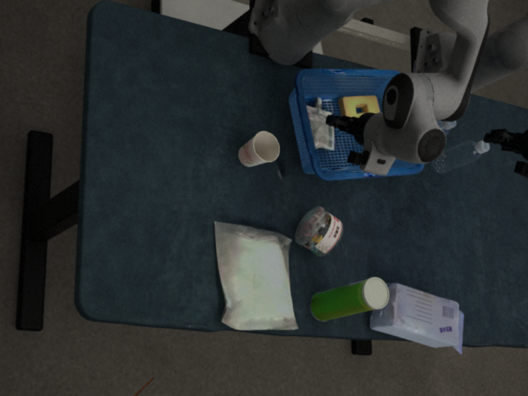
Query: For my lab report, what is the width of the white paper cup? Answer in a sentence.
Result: My estimate is 0.07 m.
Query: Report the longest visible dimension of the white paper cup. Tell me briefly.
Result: Maybe 0.10 m.
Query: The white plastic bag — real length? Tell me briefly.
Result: Roughly 0.23 m at its longest.
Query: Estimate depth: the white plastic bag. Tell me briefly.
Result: Maybe 2.12 m.
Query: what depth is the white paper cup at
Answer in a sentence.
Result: The depth is 2.19 m.
